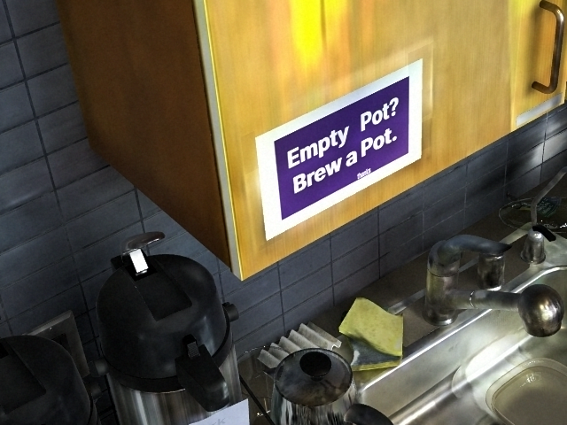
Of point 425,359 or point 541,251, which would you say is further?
point 541,251

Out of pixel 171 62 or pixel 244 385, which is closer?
pixel 171 62

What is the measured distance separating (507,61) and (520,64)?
24 mm

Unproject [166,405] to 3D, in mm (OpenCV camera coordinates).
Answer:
(-126, 207, 1053)

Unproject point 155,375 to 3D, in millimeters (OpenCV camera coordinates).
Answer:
(-134, 171, 1028)

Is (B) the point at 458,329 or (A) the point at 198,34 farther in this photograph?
(B) the point at 458,329

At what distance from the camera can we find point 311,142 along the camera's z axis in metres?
0.90

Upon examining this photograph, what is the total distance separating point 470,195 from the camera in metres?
1.66

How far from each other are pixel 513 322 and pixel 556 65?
664 millimetres

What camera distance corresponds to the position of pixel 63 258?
46.52 inches

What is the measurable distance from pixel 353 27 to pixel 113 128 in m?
0.30

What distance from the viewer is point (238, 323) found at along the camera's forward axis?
1439 mm

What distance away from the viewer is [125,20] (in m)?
0.89

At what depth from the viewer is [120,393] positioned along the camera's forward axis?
1071 mm

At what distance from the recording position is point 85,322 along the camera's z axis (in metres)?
1.25

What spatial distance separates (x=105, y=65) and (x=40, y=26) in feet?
0.34

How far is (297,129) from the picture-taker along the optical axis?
0.88 metres
